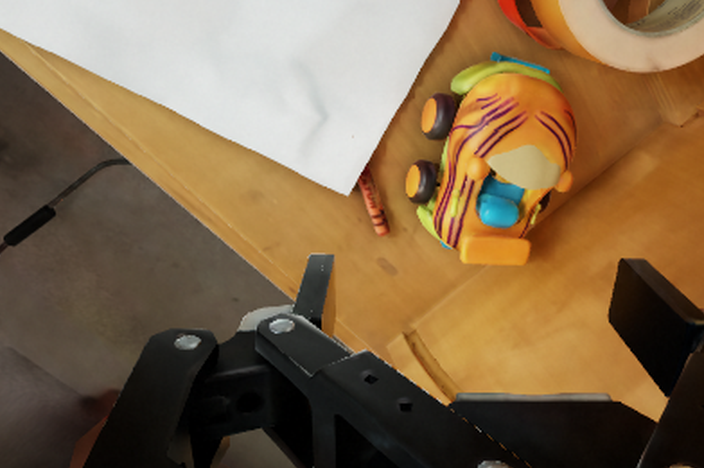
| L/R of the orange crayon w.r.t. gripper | Left. |
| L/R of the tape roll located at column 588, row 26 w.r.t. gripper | Right. |
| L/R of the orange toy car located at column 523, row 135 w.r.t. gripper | Right. |
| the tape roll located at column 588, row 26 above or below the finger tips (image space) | Above. |
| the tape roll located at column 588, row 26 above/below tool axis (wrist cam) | Up: 0.07 metres. |
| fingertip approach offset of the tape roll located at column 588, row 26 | 0.16 metres. |
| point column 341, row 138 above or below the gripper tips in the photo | Above. |
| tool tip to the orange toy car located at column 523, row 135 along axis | 0.15 metres. |
